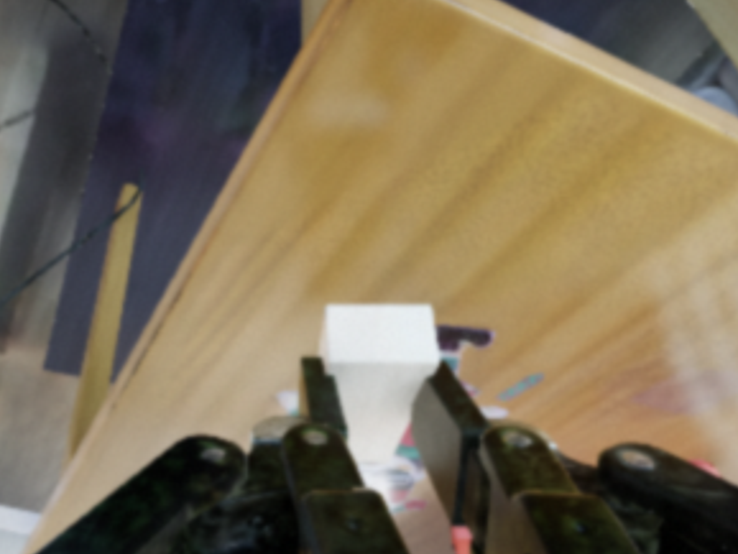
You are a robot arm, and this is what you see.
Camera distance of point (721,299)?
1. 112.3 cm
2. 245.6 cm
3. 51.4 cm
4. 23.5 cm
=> 4
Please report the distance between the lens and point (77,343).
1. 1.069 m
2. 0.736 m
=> 1
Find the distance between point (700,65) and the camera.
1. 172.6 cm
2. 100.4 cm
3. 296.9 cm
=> 2
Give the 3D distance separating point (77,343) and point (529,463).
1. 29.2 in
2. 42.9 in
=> 2
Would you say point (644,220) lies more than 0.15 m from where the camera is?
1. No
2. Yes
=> 2
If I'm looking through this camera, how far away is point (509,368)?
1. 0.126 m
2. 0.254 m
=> 2
